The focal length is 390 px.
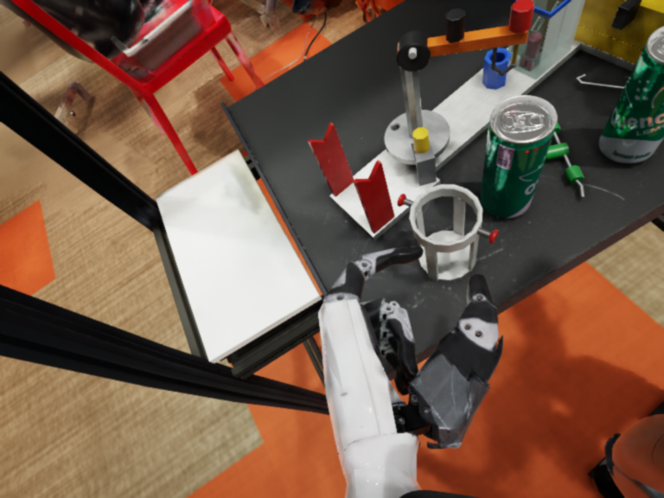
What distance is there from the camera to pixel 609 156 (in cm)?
42.4

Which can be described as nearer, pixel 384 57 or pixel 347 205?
pixel 347 205

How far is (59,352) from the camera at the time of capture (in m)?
0.298

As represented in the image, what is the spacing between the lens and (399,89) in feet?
1.843

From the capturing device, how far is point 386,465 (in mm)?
174

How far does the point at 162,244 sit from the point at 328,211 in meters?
0.260

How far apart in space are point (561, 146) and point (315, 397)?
67.7 cm

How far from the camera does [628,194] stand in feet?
1.353

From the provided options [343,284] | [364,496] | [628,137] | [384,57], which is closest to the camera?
[364,496]

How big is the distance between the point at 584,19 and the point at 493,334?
1.533 ft

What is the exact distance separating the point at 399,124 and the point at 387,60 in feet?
0.602

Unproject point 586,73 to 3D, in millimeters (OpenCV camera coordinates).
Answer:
(317, -219, 491)

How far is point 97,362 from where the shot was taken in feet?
1.084

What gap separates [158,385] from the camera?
39.7 centimetres

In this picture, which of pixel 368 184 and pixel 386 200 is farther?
pixel 386 200

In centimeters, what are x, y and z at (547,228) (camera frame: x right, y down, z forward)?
(22.9, -2.2, 41.9)

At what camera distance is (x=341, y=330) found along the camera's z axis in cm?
21.4
